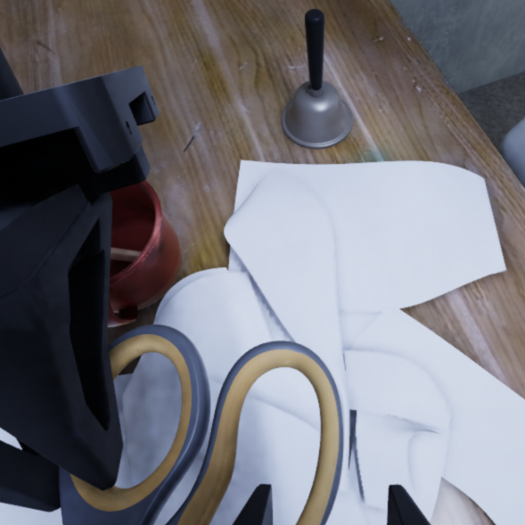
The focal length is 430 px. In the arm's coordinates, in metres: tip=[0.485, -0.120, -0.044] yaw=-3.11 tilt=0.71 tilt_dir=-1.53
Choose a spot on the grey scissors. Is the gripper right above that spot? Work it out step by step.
Grey scissors: at (86, 505)
Where the gripper would land: (329, 498)
Offset right in the picture: about -0.064 m
Offset up in the picture: about -0.003 m
Picture right, in the arm's axes = (cos(yaw), sin(yaw)) = (cos(-3.11), sin(-3.11)) = (-1.000, -0.032)
Picture up, in the arm's axes = (-sin(yaw), cos(yaw)) = (0.032, -1.000)
Move = offset right * picture right + offset up * picture up = -0.064 * (-1.000, -0.032) + (-0.003) * (0.032, -1.000) = (0.064, 0.005) m
Target = tip + move = (0.485, -0.120) + (0.064, 0.005) = (0.549, -0.115) m
Length of the move = sqrt(0.064^2 + 0.005^2) = 0.064 m
Lined up (within 0.02 m)? 0.064 >= 0.02, so no
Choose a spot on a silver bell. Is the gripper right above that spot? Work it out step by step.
Silver bell: at (329, 118)
Where the gripper would land: (329, 498)
Offset right in the picture: about 0.004 m
Offset up in the picture: about 0.281 m
Picture right, in the arm's axes = (cos(yaw), sin(yaw)) = (cos(-3.11), sin(-3.11)) = (-1.000, -0.032)
Picture up, in the arm's axes = (-sin(yaw), cos(yaw)) = (0.032, -1.000)
Move = offset right * picture right + offset up * picture up = 0.004 * (-1.000, -0.032) + 0.281 * (0.032, -1.000) = (0.005, -0.281) m
Target = tip + move = (0.485, -0.120) + (0.005, -0.281) = (0.490, -0.401) m
Length of the move = sqrt(0.005^2 + (-0.281)^2) = 0.281 m
Lined up (within 0.02 m)? 0.281 >= 0.02, so no
